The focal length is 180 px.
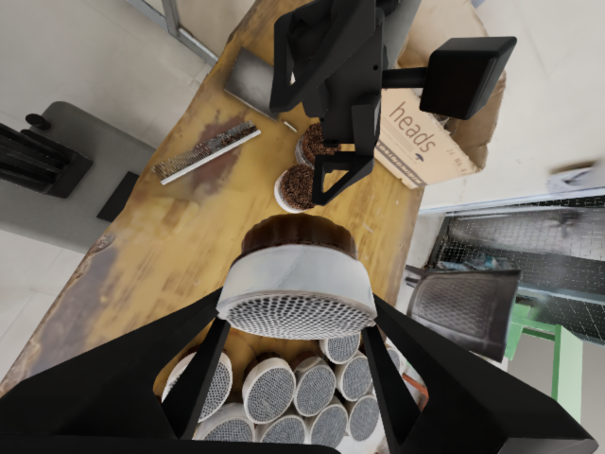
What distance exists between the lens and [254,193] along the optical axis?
33.3 cm

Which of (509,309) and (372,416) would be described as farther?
(509,309)

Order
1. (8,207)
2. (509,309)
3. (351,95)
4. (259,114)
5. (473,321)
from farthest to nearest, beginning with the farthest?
(473,321) > (509,309) > (8,207) > (259,114) > (351,95)

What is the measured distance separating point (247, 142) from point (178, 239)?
0.21 m

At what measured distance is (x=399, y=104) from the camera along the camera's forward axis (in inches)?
12.54

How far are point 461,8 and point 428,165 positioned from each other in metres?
0.32

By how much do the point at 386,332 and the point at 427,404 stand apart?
25 mm

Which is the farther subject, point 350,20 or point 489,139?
point 489,139

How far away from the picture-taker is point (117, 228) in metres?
0.25

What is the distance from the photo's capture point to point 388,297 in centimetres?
47.4

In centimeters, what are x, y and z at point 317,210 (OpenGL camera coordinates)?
(3.2, 3.6, -39.0)

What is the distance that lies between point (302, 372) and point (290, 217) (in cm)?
33.8

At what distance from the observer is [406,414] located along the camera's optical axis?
0.07 metres

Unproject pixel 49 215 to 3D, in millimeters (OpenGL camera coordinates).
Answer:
(-836, 39, -585)

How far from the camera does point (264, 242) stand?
9.2 centimetres

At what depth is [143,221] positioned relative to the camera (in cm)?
26.2

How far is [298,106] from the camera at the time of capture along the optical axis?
14.96 inches
